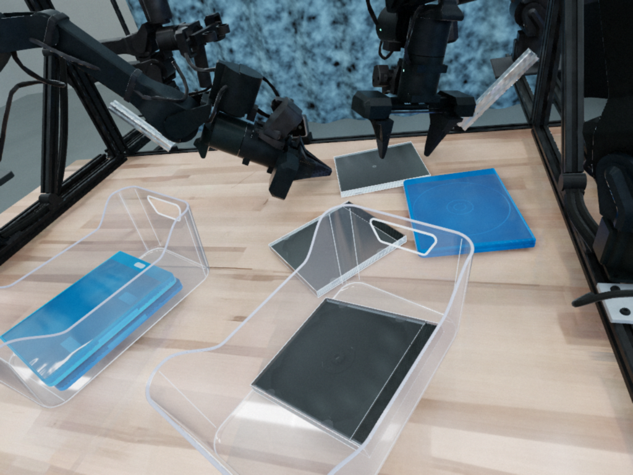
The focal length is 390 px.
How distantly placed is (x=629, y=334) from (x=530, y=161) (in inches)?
13.25

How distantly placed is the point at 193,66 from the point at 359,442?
53.6cm

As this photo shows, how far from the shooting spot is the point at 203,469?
337 mm

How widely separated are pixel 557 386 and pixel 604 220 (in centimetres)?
16.3

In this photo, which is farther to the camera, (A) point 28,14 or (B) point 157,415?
(A) point 28,14

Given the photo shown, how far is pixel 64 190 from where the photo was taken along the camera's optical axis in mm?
840

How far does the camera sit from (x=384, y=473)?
1.011ft

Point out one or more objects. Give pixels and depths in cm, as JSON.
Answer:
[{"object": "dark jewel case", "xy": [403, 156], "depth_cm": 67.1}, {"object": "clear plastic bin", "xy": [215, 428], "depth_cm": 35.6}]

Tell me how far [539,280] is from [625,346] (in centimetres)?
10.8

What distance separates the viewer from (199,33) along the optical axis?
950mm

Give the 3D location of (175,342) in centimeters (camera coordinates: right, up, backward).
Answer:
(-16.3, -12.1, -45.6)

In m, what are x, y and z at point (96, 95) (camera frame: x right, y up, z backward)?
(-0.476, 0.307, -0.850)

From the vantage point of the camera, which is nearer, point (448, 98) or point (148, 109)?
point (148, 109)

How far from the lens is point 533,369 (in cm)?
35.0

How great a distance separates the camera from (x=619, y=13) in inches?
11.91

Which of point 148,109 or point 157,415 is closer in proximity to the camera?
point 157,415

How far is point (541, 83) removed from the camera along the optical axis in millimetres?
604

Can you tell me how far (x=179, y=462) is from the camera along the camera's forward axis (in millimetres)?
345
